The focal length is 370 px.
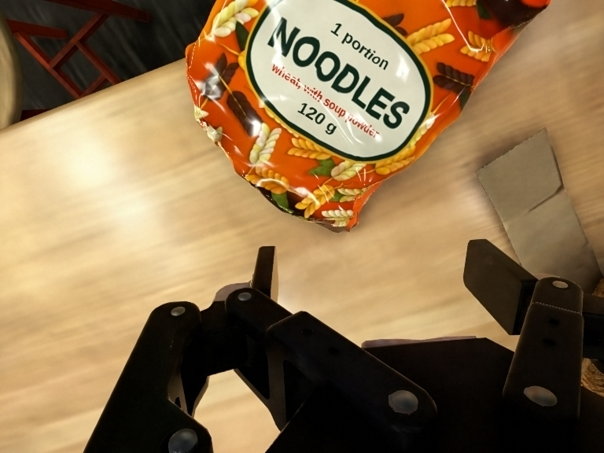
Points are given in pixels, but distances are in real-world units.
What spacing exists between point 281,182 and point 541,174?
15.9 centimetres

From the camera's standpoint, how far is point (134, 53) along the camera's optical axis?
3.667 feet

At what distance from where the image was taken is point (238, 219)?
245 mm

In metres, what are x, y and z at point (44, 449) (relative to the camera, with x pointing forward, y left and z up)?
(0.313, 0.215, -0.186)

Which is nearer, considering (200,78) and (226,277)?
(200,78)

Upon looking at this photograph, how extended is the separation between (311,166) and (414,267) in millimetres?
111

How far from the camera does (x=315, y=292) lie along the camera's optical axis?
26.6 centimetres

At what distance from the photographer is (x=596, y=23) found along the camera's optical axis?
209 millimetres

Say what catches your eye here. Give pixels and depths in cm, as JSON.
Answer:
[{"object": "brown cardboard strip", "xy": [534, 222], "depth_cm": 24.6}]

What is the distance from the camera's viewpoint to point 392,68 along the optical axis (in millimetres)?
175

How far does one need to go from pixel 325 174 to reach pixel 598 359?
0.451ft

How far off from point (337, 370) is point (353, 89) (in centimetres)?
13.8

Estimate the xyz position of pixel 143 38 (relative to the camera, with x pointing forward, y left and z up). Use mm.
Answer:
(1104, 467, 555)

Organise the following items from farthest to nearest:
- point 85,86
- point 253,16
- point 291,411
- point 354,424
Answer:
point 85,86 → point 253,16 → point 291,411 → point 354,424

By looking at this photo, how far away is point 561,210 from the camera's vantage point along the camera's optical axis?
24.4cm

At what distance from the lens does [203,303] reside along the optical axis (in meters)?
0.267

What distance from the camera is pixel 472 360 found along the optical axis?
0.286 feet

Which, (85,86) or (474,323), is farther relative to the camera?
(85,86)
